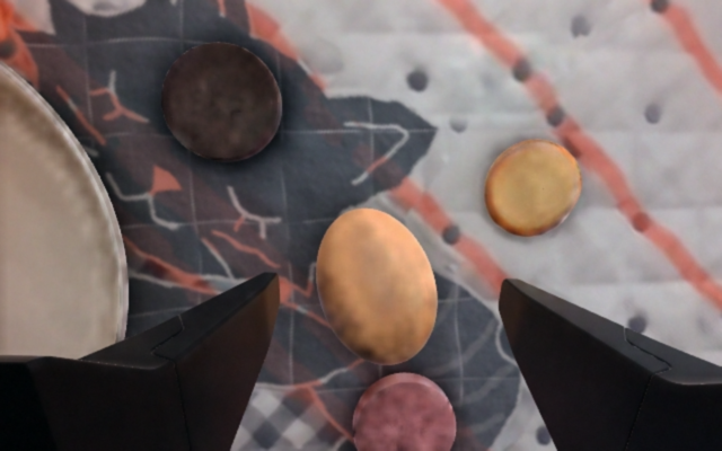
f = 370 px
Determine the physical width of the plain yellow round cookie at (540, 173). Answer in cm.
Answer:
4.0 centimeters
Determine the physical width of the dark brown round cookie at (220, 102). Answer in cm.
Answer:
4.6 centimeters
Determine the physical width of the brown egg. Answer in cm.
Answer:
4.1 centimeters
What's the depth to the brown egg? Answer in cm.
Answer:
12.1 centimeters
